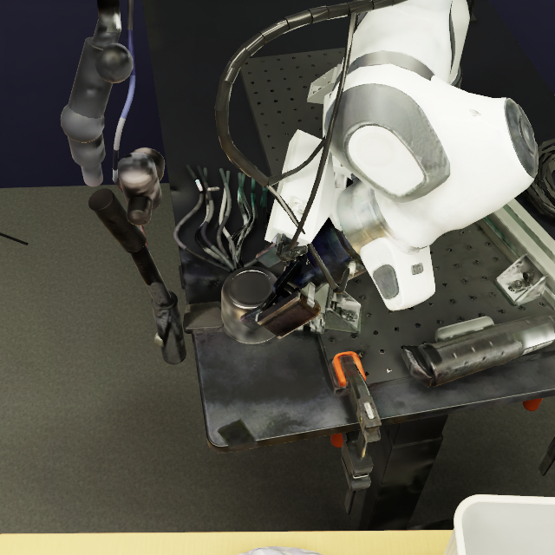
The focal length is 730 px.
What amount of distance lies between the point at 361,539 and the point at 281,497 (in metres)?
0.819

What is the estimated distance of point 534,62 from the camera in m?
1.938

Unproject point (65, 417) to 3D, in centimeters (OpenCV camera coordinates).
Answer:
(-49.3, 32.6, 169.2)

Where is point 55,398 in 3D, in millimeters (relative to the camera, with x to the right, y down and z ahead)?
(-527, 287, 1724)

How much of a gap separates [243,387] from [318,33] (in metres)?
0.688

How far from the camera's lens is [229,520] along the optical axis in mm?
1542

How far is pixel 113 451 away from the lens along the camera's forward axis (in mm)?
1640

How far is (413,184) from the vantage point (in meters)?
0.591

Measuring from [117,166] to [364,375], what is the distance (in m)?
0.346

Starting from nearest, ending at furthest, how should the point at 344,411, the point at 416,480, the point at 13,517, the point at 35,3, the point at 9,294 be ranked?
1. the point at 344,411
2. the point at 416,480
3. the point at 13,517
4. the point at 35,3
5. the point at 9,294

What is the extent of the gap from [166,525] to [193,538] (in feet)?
2.631

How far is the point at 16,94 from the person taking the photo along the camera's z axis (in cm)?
192.4

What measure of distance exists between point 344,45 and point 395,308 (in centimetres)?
67.3

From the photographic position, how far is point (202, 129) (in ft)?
3.490

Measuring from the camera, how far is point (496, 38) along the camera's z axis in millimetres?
1219

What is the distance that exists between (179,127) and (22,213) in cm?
120.2

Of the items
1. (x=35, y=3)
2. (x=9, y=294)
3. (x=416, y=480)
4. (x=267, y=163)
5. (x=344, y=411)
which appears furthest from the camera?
(x=9, y=294)

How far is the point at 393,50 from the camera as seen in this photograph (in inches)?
23.12

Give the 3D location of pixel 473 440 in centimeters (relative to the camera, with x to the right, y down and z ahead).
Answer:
(45.0, 37.4, 166.7)

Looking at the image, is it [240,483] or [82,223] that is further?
[82,223]

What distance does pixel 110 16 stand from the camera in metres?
0.528

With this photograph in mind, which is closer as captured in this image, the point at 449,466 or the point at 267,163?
the point at 267,163

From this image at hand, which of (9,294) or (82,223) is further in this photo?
(82,223)
